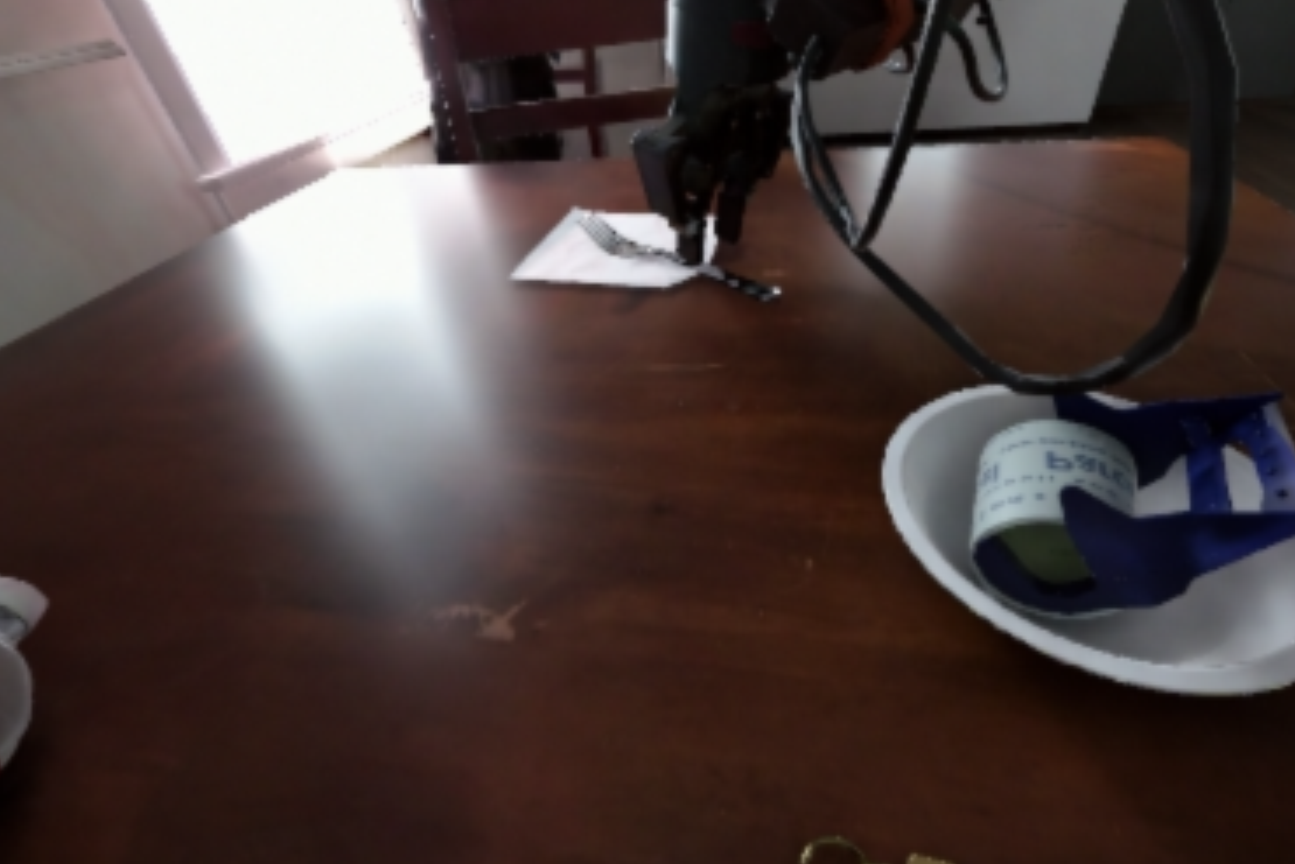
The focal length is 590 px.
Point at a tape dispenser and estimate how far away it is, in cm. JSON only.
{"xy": [1072, 498], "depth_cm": 17.9}
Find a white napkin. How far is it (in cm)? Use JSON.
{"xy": [575, 264], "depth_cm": 49.3}
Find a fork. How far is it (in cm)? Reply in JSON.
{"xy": [761, 292], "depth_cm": 41.9}
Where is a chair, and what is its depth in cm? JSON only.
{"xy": [484, 22], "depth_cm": 75.7}
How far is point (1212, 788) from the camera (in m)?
0.169
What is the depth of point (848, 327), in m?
0.380
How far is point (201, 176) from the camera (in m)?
1.206
